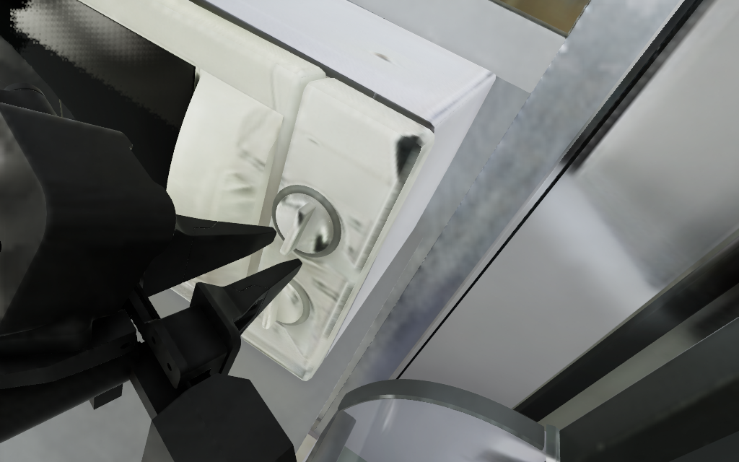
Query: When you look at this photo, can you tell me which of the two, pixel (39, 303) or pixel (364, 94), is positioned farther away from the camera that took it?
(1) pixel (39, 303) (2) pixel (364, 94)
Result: (2) pixel (364, 94)
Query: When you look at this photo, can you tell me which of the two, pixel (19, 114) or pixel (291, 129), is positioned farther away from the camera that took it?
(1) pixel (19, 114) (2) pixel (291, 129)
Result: (2) pixel (291, 129)
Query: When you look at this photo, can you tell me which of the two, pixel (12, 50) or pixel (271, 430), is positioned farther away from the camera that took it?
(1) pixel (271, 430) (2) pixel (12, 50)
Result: (2) pixel (12, 50)
